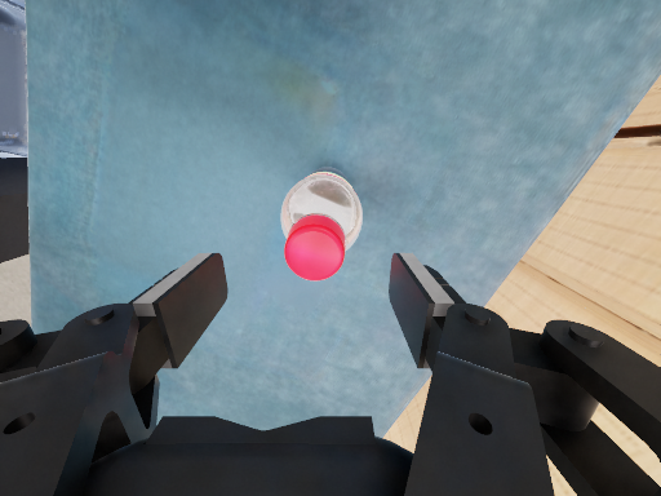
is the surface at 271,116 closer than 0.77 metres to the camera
Yes
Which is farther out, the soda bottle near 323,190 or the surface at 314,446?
The soda bottle near 323,190
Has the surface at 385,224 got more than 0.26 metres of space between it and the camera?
Yes
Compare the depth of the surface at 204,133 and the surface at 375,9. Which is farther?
The surface at 204,133
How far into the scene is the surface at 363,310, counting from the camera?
~0.413 metres
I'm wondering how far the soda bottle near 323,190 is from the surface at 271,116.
~0.215 metres
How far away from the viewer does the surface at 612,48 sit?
~0.282 metres
